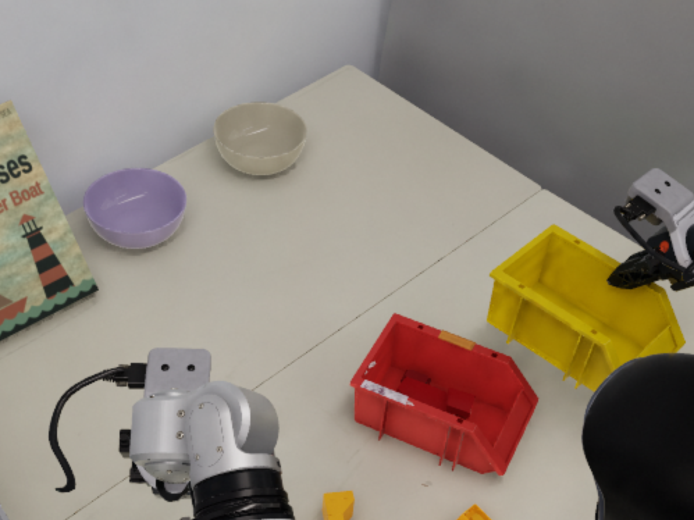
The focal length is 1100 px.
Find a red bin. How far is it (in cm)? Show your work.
Location: (477, 376)
Endpoints: (361, 363), (524, 431)
Apparent size = sqrt((524 - 361)**2 + (431 - 363)**2) = 177 px
True size ~ 19.3 cm
Depth = focal length * true size / apparent size = 1100 * 19.3 / 177 = 119.9 cm
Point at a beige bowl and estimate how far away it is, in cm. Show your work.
Location: (274, 142)
Endpoints: (214, 138), (305, 138)
Apparent size = 305 - 214 = 91 px
True size ~ 13.1 cm
Depth = focal length * true size / apparent size = 1100 * 13.1 / 91 = 158.4 cm
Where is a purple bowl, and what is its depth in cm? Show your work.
Location: (130, 212)
Endpoints: (83, 208), (184, 208)
Apparent size = 184 - 83 = 101 px
True size ~ 13.0 cm
Depth = focal length * true size / apparent size = 1100 * 13.0 / 101 = 141.6 cm
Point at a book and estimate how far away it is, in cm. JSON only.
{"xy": [14, 259], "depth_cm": 129.4}
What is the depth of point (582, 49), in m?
1.618
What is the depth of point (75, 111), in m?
1.409
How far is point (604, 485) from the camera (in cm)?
65.3
